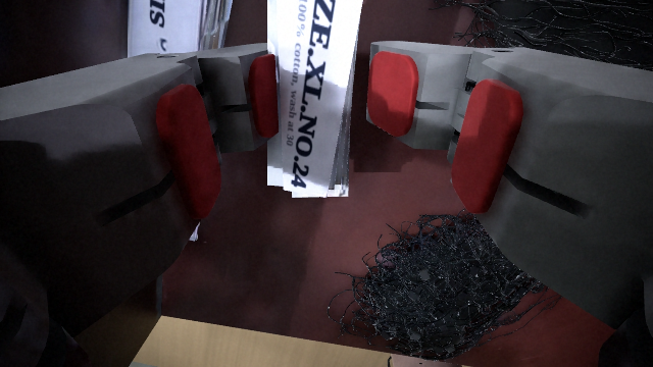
Would point (205, 319) be more than 10 centimetres from the camera in this shot? True or false?
=> True
Not the pixel distance, the real one: how far is point (213, 329) from point (242, 264) in centimetres?
=> 146.9
Which is closest to the camera between point (550, 301) and point (385, 12)?
=> point (385, 12)
What depth would a depth sensor at the camera report for point (213, 329) in centimetres?
=> 144.3
